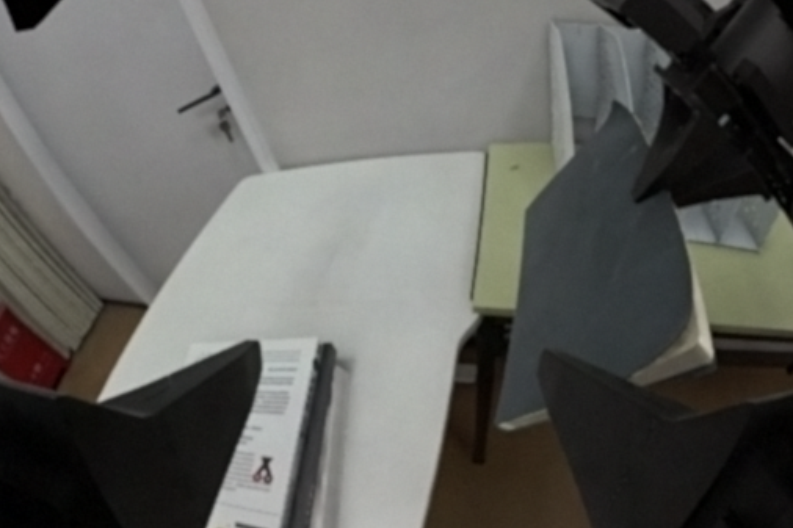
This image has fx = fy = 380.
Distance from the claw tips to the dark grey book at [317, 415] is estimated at 0.274m.
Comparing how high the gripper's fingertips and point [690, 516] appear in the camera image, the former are higher.
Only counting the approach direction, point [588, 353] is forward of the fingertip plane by 0.053m.
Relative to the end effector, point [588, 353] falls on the right.
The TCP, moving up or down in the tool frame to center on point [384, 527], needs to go 0.252m down.
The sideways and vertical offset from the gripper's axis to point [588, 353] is 0.100m right and 0.027m down.
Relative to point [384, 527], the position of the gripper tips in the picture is higher.
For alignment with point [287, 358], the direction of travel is left.
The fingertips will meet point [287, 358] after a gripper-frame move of 0.102m left, 0.142m down and 0.251m forward.
